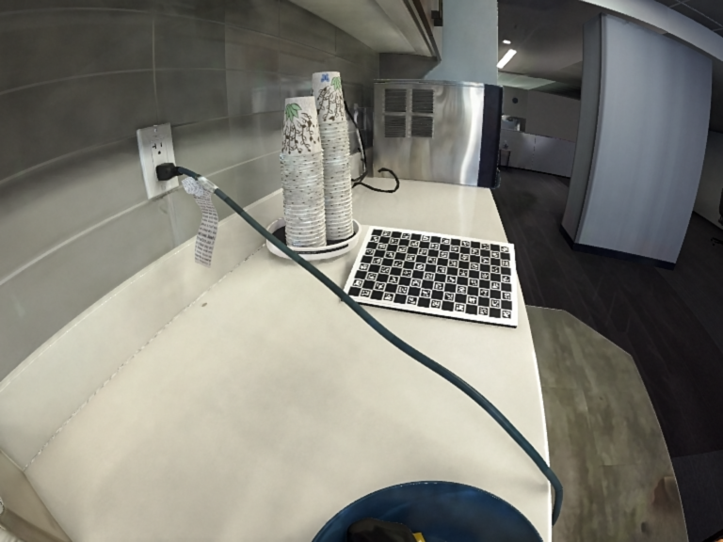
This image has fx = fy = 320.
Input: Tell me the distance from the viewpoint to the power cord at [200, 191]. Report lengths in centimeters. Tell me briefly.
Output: Along the camera's viewing axis, the power cord at [200, 191] is 40.9 cm out.
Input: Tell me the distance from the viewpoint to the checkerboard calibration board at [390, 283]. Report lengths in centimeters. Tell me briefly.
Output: Along the camera's viewing axis, the checkerboard calibration board at [390, 283] is 54.9 cm out.
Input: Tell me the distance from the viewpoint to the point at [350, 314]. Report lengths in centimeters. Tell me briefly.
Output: Along the camera's viewing axis, the point at [350, 314] is 50.8 cm out.
